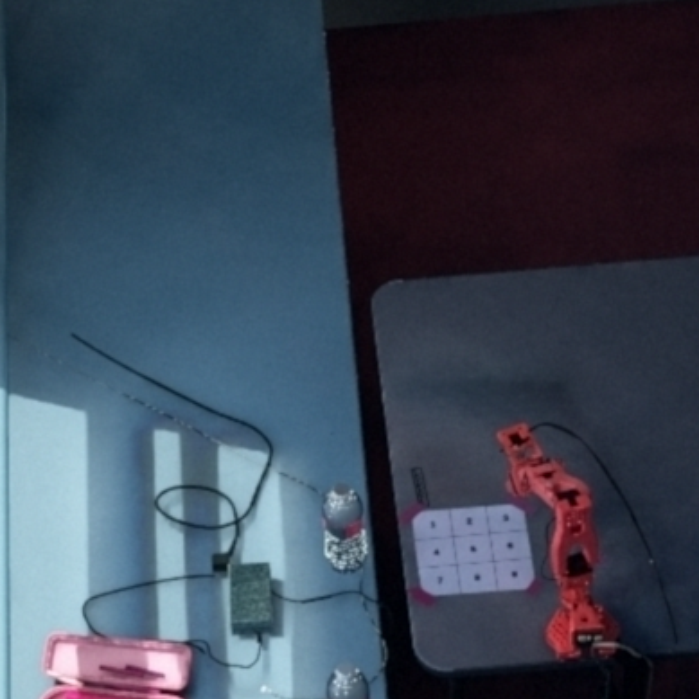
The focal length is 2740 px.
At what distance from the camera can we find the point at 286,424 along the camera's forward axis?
466.0 cm

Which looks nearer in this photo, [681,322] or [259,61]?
[681,322]

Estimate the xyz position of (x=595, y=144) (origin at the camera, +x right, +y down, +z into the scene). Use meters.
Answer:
(0.544, -0.453, 6.090)

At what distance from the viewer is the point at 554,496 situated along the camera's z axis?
13.573 feet

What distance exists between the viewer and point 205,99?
5244 mm

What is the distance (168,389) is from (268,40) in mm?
935

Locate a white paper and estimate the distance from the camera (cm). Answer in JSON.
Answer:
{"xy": [482, 534], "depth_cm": 442.2}

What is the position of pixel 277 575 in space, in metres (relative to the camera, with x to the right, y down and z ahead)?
(-0.116, 0.367, 4.435)

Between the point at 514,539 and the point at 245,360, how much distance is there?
25.24 inches

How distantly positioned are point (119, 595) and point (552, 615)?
2.301 ft

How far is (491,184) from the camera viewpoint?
19.749ft

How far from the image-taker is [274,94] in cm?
524.5

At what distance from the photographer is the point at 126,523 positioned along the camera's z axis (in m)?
4.526

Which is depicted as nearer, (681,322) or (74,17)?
(681,322)

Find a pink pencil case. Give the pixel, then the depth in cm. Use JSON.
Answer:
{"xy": [92, 662], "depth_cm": 430.1}

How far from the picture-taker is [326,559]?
4.453 metres

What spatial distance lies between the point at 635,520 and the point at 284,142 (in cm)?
121.0

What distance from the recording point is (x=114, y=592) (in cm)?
442.3

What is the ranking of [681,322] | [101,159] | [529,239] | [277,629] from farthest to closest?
[529,239] > [101,159] > [681,322] > [277,629]

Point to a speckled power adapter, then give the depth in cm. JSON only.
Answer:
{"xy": [250, 584], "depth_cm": 437.5}
